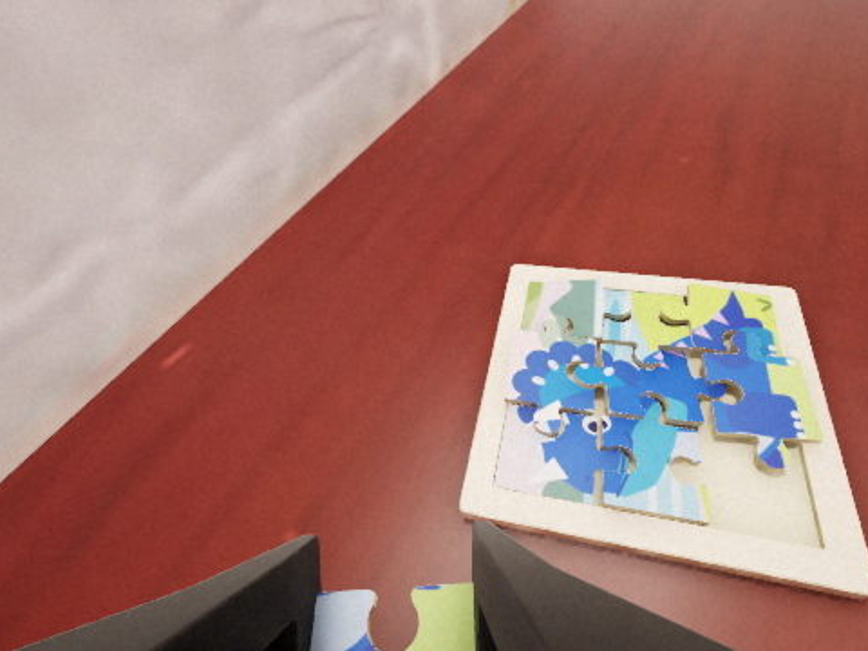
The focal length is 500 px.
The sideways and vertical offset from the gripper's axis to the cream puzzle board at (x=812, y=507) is 11.3 cm to the right and 1.5 cm down.
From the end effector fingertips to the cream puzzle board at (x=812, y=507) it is 12.3 cm.
